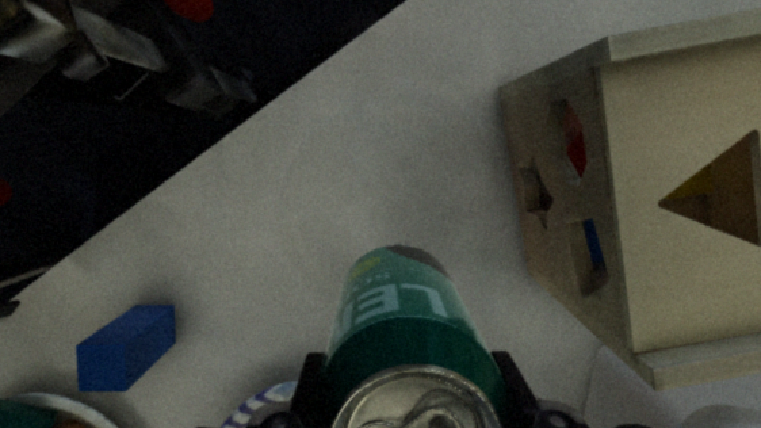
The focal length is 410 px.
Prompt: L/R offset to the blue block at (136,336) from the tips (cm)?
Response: About 16.3 cm to the left.

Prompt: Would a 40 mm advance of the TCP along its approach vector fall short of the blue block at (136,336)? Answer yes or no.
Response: Yes

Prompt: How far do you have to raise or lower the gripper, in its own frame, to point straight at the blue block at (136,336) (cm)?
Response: Shift 3.3 cm down.

